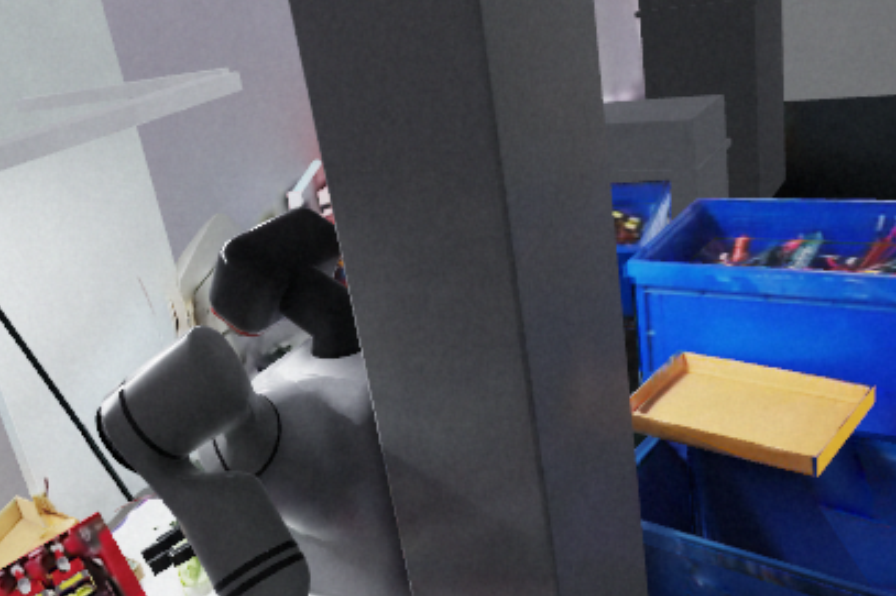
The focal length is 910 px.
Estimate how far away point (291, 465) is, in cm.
79.3
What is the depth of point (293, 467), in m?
0.794
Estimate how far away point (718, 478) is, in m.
1.501
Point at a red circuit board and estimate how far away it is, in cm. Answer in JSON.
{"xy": [60, 568], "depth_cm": 99.9}
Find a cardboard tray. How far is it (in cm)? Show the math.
Location: (720, 412)
Opposite edges: (634, 392), (851, 432)
Span in the image = √((851 - 634)² + (432 - 392)²) = 221 px
True span ≈ 33.1 cm
Distance = focal length × true span / span in the image = 910 × 33.1 / 221 = 136.3 cm
